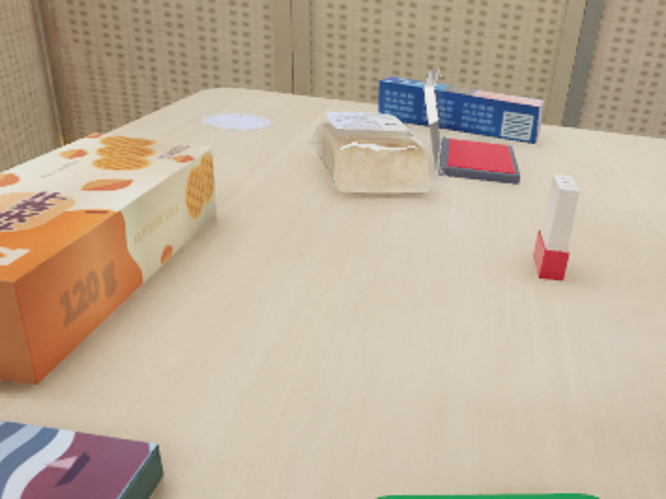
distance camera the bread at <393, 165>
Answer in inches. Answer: approx. 21.8 in
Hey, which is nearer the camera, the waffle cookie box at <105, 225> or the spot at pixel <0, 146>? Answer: the waffle cookie box at <105, 225>
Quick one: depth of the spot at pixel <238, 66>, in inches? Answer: approx. 51.3 in
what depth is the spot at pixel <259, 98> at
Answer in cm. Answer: approx. 91.2 cm
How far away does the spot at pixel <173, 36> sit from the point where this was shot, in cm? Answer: approx. 131.6 cm
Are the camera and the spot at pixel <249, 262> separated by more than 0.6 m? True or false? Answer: false
